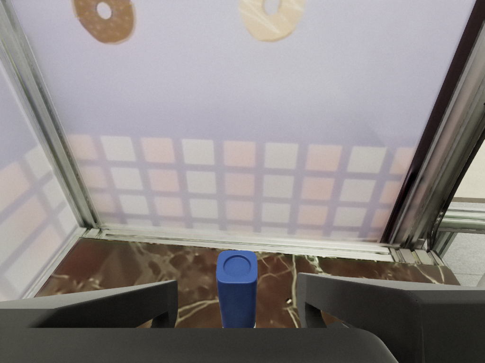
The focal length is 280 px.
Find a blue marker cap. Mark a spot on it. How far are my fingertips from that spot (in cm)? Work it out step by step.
Where the fingertips would meet: at (237, 292), depth ≈ 11.7 cm
Blue marker cap: at (239, 306), depth ≈ 11.1 cm
Forward = object depth - fingertip depth = 11.1 - 11.7 = -0.6 cm
Right of the fingertips ≈ 0.1 cm
Down from the fingertips ≈ 0.3 cm
Total distance = √(forward² + right² + down²) = √((-0.6)² + 0.1² + 0.3²) = 0.7 cm
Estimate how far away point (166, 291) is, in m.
0.100
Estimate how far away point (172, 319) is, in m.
0.108
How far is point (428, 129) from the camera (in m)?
0.460
